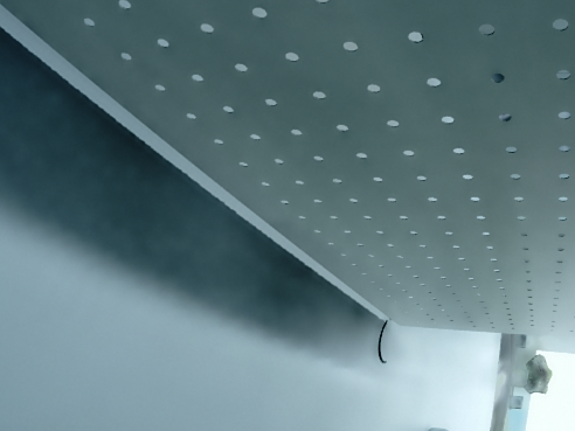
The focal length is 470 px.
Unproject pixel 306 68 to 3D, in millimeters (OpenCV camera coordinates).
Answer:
(7, -61, 187)

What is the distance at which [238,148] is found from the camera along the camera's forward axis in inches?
10.49

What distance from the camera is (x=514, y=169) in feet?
0.706

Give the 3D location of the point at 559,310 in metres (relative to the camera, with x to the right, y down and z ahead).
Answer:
(0.280, 0.098, 0.419)

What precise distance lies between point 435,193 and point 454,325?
379 mm

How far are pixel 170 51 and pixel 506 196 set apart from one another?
192 mm

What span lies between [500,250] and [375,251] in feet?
0.339

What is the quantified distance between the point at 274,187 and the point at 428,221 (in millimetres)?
104

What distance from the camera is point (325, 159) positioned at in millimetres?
255

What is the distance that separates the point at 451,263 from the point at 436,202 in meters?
0.111

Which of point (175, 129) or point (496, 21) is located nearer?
point (496, 21)

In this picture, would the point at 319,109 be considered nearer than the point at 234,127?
Yes

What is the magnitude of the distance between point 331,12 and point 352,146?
9.1cm

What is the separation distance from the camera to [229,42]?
18.2 cm

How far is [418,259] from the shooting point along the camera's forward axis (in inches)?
14.61

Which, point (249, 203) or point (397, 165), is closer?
point (397, 165)

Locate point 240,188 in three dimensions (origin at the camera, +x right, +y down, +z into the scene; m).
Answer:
(-0.033, -0.018, 0.319)

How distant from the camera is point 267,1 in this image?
15.7 centimetres

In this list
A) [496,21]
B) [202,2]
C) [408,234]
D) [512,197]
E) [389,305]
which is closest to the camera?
[496,21]

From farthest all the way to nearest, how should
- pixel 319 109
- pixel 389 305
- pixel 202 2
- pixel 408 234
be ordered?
pixel 389 305 → pixel 408 234 → pixel 319 109 → pixel 202 2

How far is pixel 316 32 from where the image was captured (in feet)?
0.545

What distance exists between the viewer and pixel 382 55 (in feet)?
0.554

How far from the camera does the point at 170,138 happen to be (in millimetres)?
273
